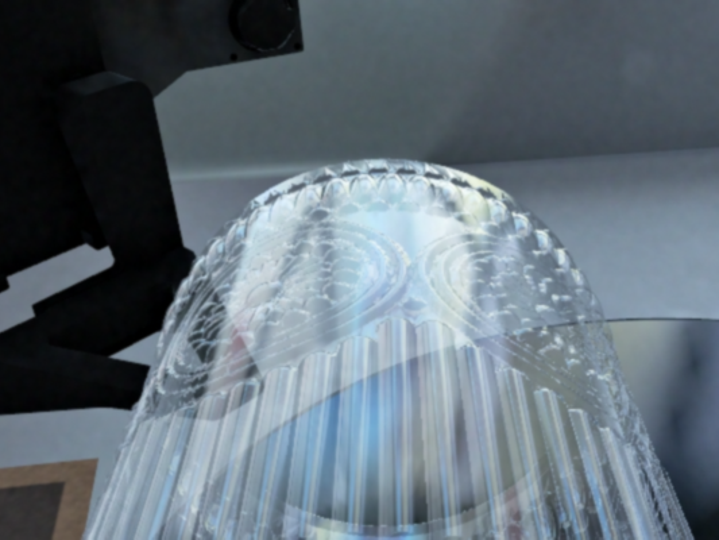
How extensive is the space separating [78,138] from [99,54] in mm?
28

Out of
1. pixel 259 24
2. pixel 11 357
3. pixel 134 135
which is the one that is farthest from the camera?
pixel 259 24

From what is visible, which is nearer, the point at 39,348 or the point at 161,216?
the point at 39,348

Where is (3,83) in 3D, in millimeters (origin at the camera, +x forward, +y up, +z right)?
(221, 49, -93)

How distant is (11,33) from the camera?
0.716 feet

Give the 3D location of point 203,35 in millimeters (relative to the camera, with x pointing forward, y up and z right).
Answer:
(261, 72, -48)

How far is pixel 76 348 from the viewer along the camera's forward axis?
22.0cm

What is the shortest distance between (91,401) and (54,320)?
0.111 ft

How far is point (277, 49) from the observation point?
0.27 m

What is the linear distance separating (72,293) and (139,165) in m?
0.04

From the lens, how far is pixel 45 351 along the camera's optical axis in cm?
20.7

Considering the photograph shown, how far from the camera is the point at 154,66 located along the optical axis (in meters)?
0.26

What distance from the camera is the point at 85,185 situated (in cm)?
23.6

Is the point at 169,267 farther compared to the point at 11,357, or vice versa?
the point at 169,267

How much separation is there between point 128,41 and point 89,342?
9.0 centimetres

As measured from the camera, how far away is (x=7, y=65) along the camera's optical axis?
0.22 m

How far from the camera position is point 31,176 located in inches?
9.23

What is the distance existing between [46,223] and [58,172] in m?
0.01

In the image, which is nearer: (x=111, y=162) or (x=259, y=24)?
(x=111, y=162)

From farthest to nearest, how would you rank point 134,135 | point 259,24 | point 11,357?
point 259,24 → point 134,135 → point 11,357

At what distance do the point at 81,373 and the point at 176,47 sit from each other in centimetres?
11.2

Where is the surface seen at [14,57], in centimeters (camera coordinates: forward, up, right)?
(22.1, 5.6, -9.0)

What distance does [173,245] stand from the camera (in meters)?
0.25
